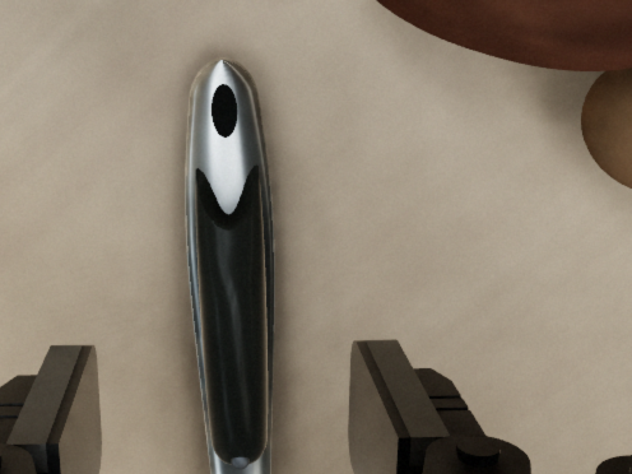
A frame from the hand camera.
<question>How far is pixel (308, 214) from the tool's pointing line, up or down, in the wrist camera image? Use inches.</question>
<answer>up 0.5 inches</answer>
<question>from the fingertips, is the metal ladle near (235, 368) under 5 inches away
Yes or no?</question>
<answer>yes</answer>
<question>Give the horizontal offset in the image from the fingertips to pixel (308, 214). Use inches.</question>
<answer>right 0.8 inches</answer>
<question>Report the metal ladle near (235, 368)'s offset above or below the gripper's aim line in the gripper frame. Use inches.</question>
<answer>down 0.8 inches</answer>
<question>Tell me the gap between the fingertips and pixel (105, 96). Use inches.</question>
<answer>3.7 inches</answer>
